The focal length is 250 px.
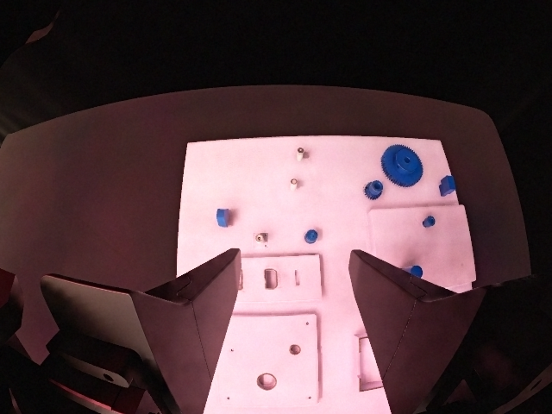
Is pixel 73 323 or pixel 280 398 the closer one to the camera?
pixel 73 323

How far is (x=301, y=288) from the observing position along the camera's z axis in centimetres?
26.4

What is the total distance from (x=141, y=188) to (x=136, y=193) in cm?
1.1

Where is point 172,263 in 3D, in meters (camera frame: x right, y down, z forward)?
(-0.128, 0.070, 0.289)

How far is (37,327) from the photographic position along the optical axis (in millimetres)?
251

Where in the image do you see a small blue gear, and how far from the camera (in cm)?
(374,192), 28.9 cm

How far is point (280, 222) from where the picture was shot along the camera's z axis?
0.30m

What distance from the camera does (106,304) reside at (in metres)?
0.04

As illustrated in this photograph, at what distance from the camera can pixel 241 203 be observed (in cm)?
30.5

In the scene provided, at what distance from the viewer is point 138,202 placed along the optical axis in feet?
1.03

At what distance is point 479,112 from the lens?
0.36 meters

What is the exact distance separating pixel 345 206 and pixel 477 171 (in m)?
0.26

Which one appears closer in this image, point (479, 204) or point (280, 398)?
point (280, 398)

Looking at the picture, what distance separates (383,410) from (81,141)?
62.2 centimetres

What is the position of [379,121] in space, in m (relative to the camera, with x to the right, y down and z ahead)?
(0.157, -0.131, 0.350)

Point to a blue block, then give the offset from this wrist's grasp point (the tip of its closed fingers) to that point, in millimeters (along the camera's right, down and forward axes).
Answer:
(443, 187), offset (220, -50, 183)

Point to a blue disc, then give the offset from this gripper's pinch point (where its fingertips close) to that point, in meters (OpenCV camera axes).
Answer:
[404,158], offset (0.159, -0.088, 0.189)

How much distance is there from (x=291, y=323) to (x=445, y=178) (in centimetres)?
27.1

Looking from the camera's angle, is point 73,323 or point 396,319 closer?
point 73,323

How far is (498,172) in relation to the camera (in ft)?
1.06
